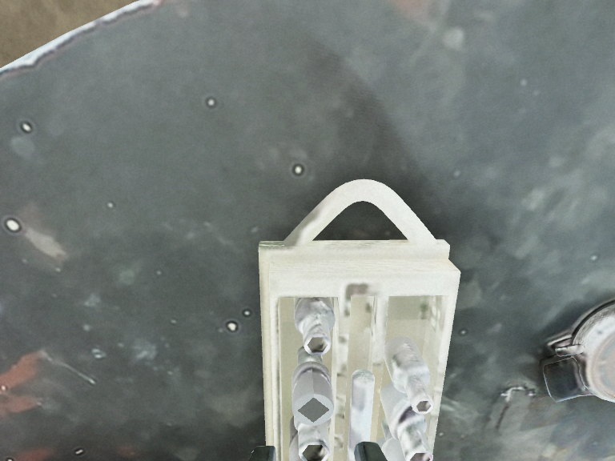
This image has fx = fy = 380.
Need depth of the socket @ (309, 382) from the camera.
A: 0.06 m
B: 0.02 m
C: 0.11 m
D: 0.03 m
C: 0.11 m
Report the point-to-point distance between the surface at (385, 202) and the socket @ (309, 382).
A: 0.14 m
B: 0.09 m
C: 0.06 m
C: 0.06 m
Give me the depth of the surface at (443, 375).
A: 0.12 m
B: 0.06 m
A: 0.12 m
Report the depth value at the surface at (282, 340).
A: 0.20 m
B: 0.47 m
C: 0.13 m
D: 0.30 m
C: 0.13 m
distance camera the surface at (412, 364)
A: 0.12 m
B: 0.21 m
A: 0.12 m
